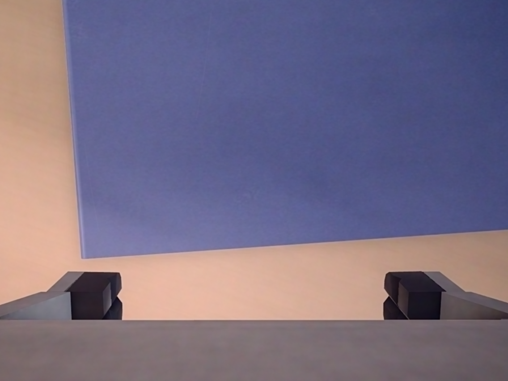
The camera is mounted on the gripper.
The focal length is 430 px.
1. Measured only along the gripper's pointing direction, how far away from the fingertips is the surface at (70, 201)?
Only counting the approach direction, the surface at (70, 201) is forward of the fingertip plane by 86 millimeters.
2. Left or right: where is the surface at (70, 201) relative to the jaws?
Relative to my fingers, the surface at (70, 201) is on my left.
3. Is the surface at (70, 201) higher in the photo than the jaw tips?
Yes.
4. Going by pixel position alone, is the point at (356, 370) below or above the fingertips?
The point at (356, 370) appears below the fingertips in the image.
